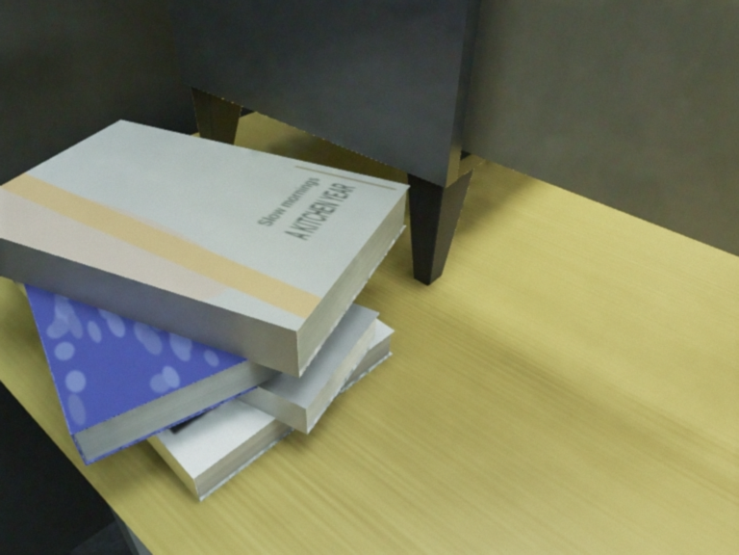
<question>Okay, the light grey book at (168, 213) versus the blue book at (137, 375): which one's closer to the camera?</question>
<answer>blue book</answer>
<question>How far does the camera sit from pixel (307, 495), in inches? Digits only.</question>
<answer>11.5</answer>
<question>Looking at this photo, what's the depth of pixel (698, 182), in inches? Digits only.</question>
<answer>11.0</answer>
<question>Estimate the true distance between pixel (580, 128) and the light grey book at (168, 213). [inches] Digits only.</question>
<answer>9.4</answer>
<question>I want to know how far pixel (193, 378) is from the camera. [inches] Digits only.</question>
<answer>10.5</answer>
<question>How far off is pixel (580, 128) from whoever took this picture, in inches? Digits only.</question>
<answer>12.1</answer>
